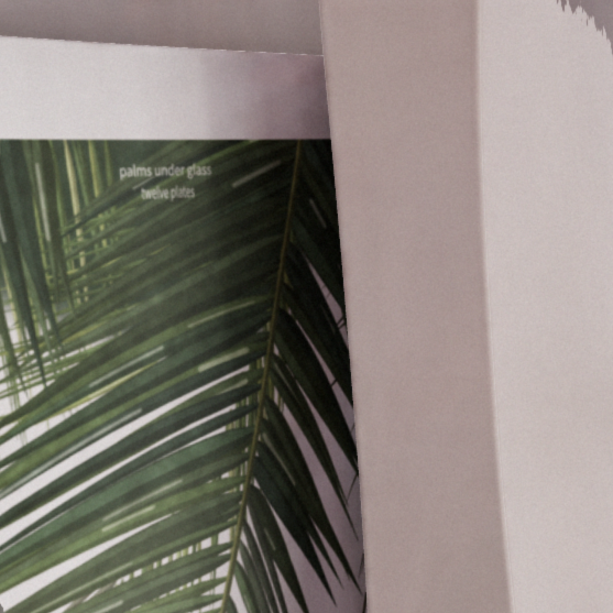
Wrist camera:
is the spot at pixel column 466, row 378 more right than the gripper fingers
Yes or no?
Yes.

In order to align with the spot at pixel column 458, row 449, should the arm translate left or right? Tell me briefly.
The spot at pixel column 458, row 449? right.

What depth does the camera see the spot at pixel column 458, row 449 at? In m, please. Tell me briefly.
About 0.234 meters.

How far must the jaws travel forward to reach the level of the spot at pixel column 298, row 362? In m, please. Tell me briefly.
Estimated 0.132 meters.

